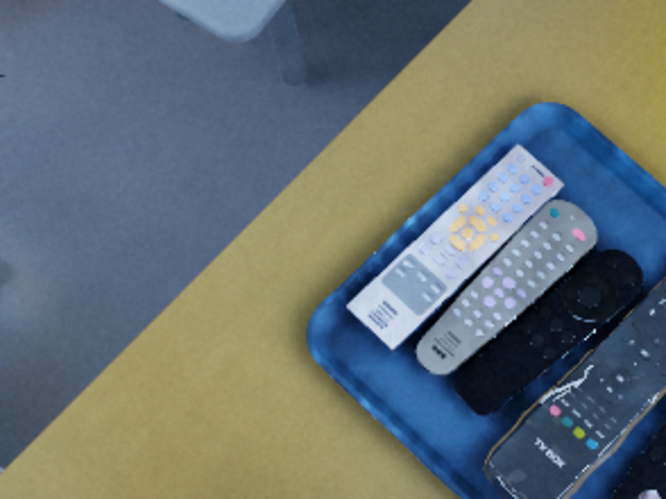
[request] Wider than 0.03 metres? I mean the white remote at column 395, row 307. Yes or no?
[reply] Yes.
[request] How far does the white remote at column 395, row 307 extend at its longest? [metres]
[reply] 0.17 metres.
[request] Estimate, in the real 3D scene, the distance from the dark grey remote at column 594, row 395 to the white remote at column 395, row 307. [metres]
[reply] 0.15 metres.
